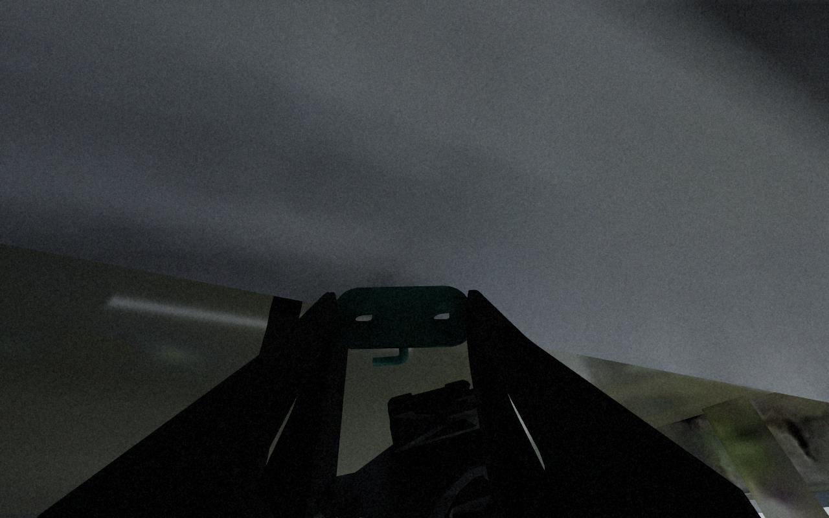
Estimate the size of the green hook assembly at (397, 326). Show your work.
Real size ≈ 4.4 cm
Edges: (334, 327), (470, 325)
Size in the image = sqrt((470 - 334)^2 + (327 - 325)^2) = 136 px
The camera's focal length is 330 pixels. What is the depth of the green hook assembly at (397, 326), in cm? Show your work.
Distance from the camera = focal length * real size / size in the image = 330 * 4.4 / 136 = 10.7 cm
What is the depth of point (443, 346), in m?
0.103
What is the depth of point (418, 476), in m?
0.202
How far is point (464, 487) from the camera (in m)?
0.187
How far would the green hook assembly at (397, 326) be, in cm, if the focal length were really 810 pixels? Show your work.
Distance from the camera = focal length * real size / size in the image = 810 * 4.4 / 136 = 26.2 cm
